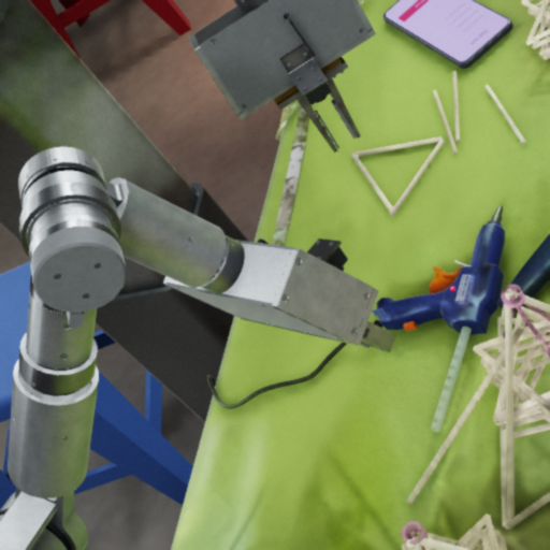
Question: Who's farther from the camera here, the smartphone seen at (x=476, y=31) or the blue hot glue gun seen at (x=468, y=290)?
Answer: the smartphone

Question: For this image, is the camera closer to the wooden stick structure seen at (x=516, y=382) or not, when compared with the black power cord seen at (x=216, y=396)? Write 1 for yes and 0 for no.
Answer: 1

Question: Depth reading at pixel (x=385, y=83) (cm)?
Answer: 121.8 cm

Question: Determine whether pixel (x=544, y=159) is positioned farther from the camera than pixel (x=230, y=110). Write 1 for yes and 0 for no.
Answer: 0

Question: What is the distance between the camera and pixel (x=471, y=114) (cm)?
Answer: 112.8 cm

